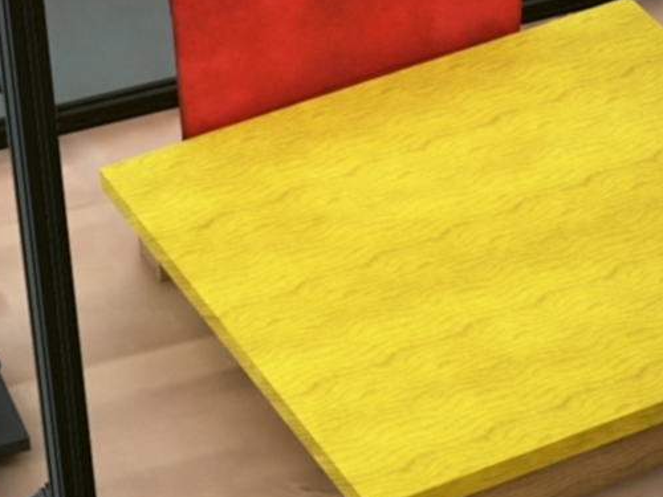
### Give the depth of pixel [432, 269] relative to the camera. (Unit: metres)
2.37 meters

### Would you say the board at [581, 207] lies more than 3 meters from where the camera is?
no

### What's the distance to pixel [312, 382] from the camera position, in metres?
2.27 meters

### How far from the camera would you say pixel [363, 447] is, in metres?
2.21 meters

